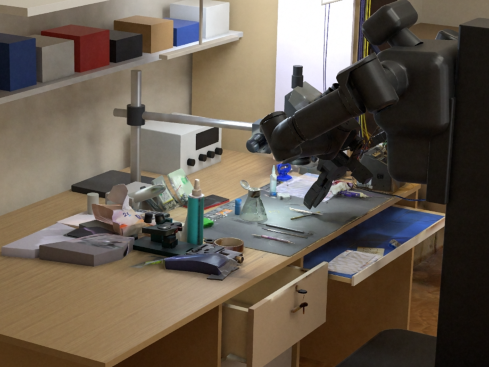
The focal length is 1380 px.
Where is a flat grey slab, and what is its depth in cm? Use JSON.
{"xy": [89, 249], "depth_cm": 366.4}
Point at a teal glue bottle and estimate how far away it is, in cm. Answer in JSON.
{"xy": [198, 202], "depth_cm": 377.1}
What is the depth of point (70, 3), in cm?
304.2
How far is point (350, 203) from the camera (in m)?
4.238
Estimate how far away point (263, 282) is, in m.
3.899
